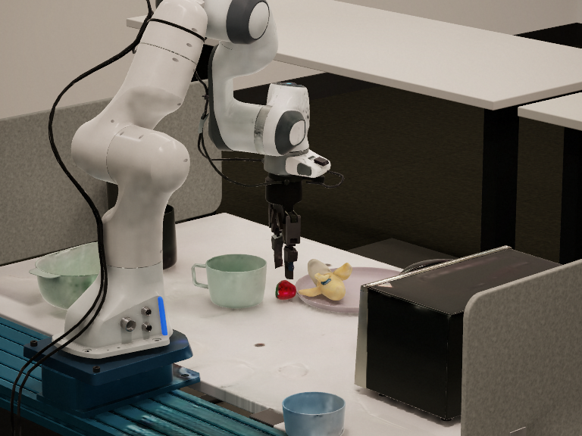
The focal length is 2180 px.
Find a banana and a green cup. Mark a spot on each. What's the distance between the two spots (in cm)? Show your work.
Banana: at (330, 288), depth ≈ 444.1 cm
Green cup: at (240, 281), depth ≈ 440.1 cm
Difference in the image plane ≈ 18.2 cm
Depth difference = 444.1 - 440.1 = 4.0 cm
Distance = sqrt(difference in the image plane^2 + depth difference^2) = sqrt(18.2^2 + 4.0^2) = 18.6 cm
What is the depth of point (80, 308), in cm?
388.9
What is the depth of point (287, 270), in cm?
441.9
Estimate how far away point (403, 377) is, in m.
3.864
